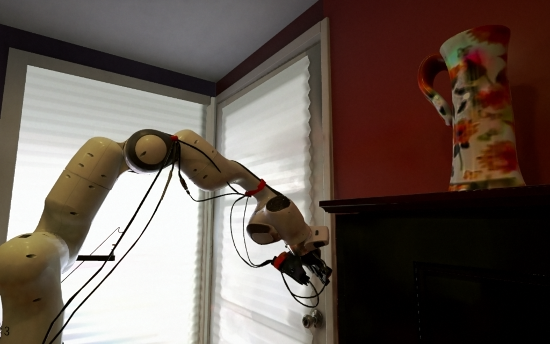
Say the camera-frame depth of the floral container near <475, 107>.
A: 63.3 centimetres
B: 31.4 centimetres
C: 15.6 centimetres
A
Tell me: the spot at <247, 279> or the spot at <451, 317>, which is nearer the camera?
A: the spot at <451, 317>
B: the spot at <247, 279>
A
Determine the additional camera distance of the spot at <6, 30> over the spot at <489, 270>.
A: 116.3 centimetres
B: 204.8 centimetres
A
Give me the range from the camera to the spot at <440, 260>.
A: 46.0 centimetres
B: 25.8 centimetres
A
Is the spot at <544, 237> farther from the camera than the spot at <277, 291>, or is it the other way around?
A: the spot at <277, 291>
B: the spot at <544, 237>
A
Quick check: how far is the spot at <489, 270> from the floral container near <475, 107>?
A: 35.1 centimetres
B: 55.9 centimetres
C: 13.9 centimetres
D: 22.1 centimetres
A
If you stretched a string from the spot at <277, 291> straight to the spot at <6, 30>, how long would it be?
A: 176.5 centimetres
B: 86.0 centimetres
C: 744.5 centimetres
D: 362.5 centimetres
A
